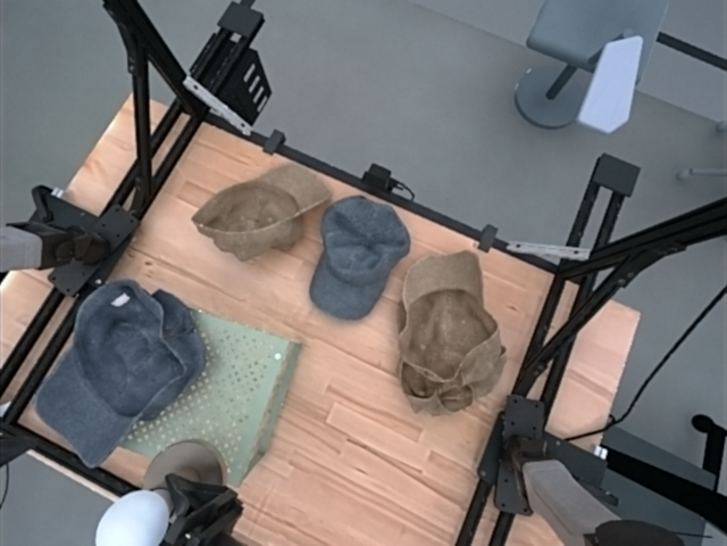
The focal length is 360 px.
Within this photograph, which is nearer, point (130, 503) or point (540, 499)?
point (130, 503)

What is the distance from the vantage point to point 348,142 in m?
1.75

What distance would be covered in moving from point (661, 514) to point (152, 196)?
6.162 ft

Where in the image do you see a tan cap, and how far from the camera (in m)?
(286, 184), 0.774 m

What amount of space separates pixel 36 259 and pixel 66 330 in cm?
19.3

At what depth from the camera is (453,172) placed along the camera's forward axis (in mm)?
1719

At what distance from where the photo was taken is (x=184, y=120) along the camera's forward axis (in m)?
0.82

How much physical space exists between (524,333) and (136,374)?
2.311 ft

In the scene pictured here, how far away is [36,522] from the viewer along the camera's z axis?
1.41 meters

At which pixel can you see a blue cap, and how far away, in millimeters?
[111, 344], 570 millimeters

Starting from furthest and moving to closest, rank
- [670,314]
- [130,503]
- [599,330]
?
[670,314] → [599,330] → [130,503]

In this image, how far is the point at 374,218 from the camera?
2.357 ft

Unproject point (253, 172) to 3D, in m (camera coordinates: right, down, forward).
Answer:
(-0.245, -0.225, 0.795)

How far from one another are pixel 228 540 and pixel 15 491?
70.01 inches

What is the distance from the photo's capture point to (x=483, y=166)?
1.73m

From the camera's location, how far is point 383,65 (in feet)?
6.01

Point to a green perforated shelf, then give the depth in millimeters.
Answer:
(243, 464), 539 millimeters

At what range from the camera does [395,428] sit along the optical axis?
69.3 centimetres

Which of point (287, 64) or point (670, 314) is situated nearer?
point (670, 314)

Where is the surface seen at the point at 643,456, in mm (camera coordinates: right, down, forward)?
(1014, 664, 1290)
